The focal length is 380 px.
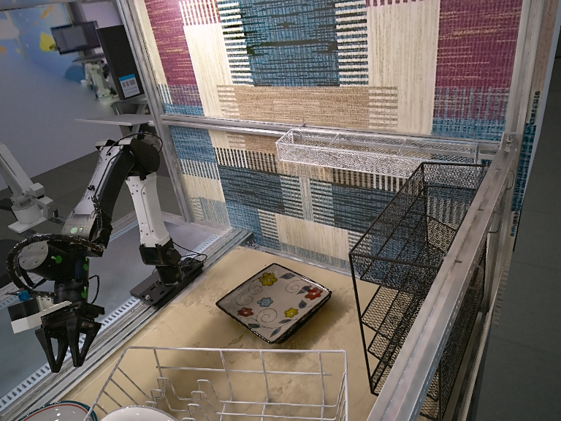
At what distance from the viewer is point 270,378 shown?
80.5cm

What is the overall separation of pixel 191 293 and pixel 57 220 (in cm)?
87.3

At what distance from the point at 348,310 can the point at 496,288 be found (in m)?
0.34

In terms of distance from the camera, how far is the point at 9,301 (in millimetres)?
1178

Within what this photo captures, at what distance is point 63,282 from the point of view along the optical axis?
2.357 feet

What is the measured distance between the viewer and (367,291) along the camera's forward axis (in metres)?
0.99

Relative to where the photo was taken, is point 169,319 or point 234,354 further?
point 169,319

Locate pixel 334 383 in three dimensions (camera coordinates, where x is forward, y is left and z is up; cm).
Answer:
(77.4, -11.0, -34.9)

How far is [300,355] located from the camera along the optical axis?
84.5cm

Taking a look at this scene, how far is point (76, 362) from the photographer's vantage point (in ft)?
2.15

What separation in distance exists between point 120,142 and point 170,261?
13.50 inches

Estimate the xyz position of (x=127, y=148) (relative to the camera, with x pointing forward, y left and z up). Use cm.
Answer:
(86.6, 34.6, 14.0)

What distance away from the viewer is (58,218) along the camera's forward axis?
62.80 inches

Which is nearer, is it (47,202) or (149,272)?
(149,272)

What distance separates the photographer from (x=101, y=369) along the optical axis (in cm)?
89.3

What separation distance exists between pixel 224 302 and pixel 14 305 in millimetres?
460

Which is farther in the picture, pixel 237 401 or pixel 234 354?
pixel 234 354
